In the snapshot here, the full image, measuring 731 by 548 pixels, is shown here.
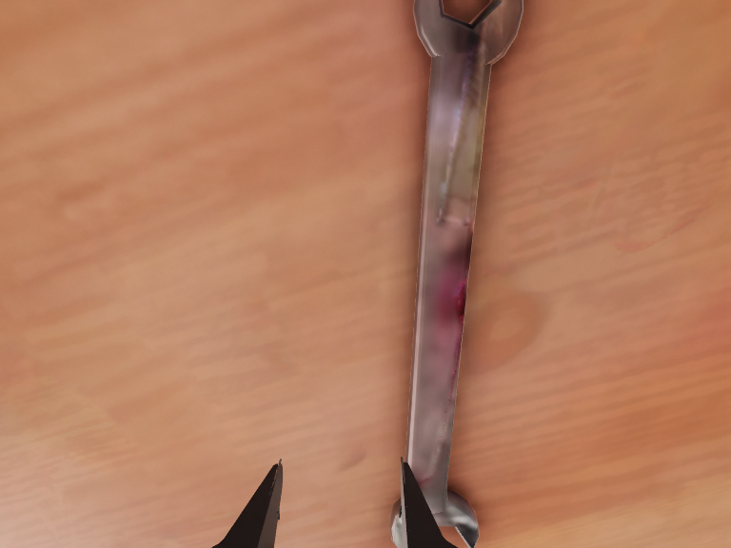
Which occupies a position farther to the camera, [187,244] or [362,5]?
[187,244]

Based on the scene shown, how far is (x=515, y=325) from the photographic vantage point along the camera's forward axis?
0.153m

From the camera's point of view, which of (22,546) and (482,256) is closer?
(482,256)

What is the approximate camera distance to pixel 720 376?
160 mm

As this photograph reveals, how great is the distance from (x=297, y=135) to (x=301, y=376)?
2.85 inches

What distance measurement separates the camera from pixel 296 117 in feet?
0.423

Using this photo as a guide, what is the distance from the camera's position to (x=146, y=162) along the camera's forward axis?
0.438ft

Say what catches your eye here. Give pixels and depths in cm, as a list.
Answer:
- open-ended spanner (442, 308): 14.1 cm

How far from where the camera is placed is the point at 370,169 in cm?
13.4

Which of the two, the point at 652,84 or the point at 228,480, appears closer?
the point at 652,84

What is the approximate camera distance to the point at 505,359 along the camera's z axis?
15.7 cm

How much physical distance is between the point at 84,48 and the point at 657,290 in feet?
0.534

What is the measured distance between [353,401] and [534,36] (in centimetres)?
11.3

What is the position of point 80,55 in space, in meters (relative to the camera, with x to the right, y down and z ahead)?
(-0.068, -0.052, 0.123)

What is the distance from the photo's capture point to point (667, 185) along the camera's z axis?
0.136m

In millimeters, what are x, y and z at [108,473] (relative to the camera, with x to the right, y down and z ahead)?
(-87, 67, 175)

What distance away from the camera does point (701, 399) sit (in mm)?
163

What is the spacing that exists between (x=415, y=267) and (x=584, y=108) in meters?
0.059
